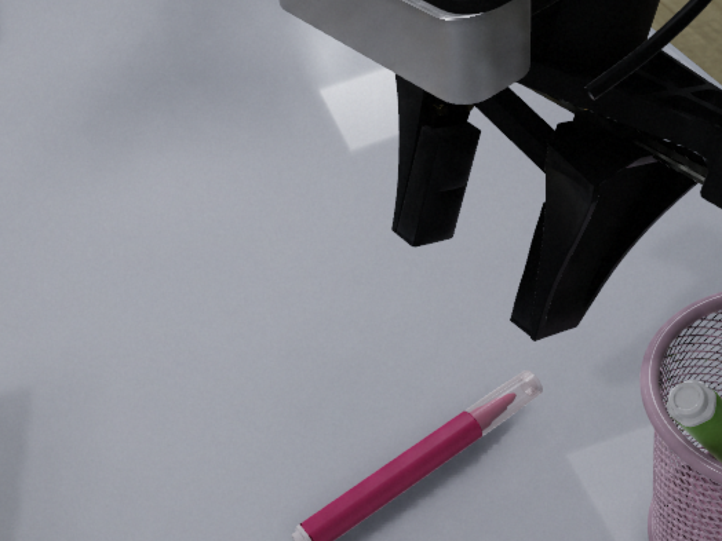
deeper object, the pink marker pen at pixel x=338, y=523 vs the spot at x=471, y=17: The pink marker pen at pixel x=338, y=523
direct distance the pink marker pen at pixel x=338, y=523–the spot at x=316, y=2: 0.241 m
the spot at x=657, y=514 depth from viewpoint: 0.376 m
the spot at x=425, y=52 or the spot at x=296, y=13 farther away: The spot at x=296, y=13
how much farther the spot at x=671, y=65 is than the spot at x=316, y=2: 0.041 m
d(the spot at x=471, y=17, the spot at x=671, y=65): 0.104 m
